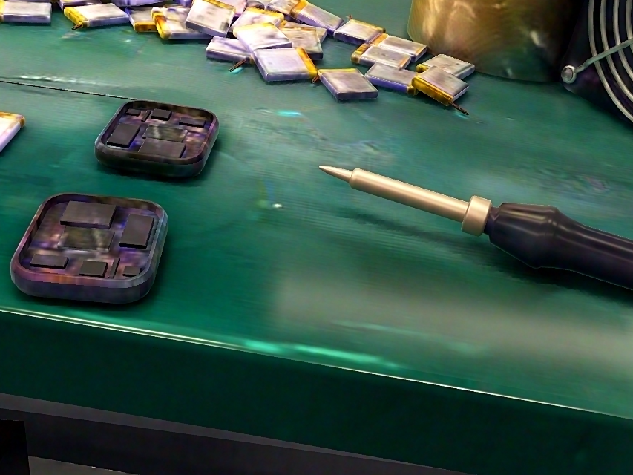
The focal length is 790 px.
Give me the range from the camera to the surface at <252, 223>. Answer in centimetres. -> Depth: 25.2 cm.
What's the distance from my viewpoint to the surface at <196, 84>? Answer in centimetres. -> 33.5 cm.
If I'm looking through this camera, how far away is the heaped pouch battery at <215, 25>? Answer in centimetres. -> Around 37.3 cm.
What is the depth value of the soldering iron at <533, 228>? Answer in centimetres. -> Roughly 23.8 cm from the viewpoint.
Now find how far the surface at <196, 84> is from the heaped pouch battery at <215, 25>. Answer in centimetres. -> roughly 5.3 cm
